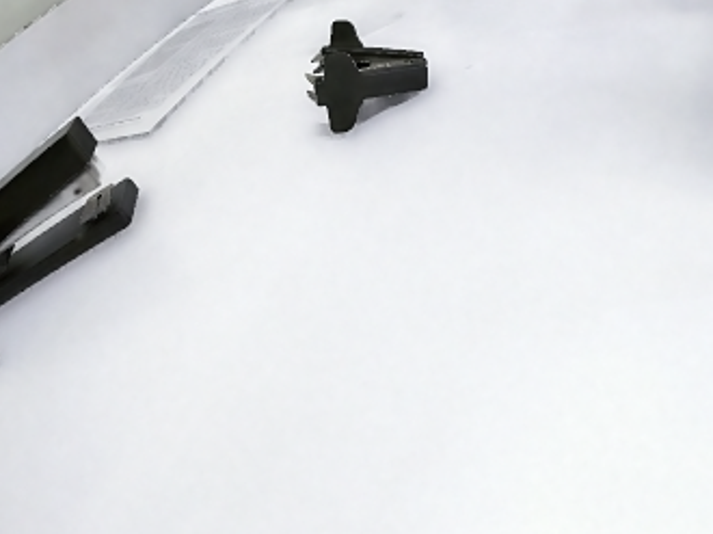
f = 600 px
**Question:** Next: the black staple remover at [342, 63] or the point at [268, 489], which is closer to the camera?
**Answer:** The point at [268, 489].

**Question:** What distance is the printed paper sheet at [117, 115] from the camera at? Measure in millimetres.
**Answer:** 456 mm.

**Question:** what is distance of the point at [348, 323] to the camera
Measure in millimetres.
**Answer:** 180 mm.

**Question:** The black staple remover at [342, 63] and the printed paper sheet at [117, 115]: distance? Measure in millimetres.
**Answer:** 283 mm.

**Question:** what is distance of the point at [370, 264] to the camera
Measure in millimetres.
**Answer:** 195 mm.

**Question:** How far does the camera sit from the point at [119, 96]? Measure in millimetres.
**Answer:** 503 mm.

